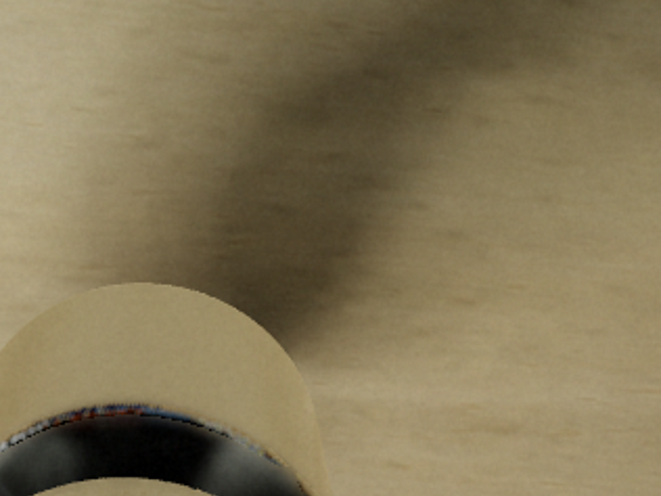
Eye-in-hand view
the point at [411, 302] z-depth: 20 centimeters.
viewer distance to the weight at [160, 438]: 13 centimeters.
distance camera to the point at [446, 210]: 20 centimeters.
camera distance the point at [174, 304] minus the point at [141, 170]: -3 centimeters.
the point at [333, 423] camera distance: 21 centimeters.
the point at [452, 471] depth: 21 centimeters.
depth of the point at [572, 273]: 20 centimeters.
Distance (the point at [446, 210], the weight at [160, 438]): 8 centimeters.
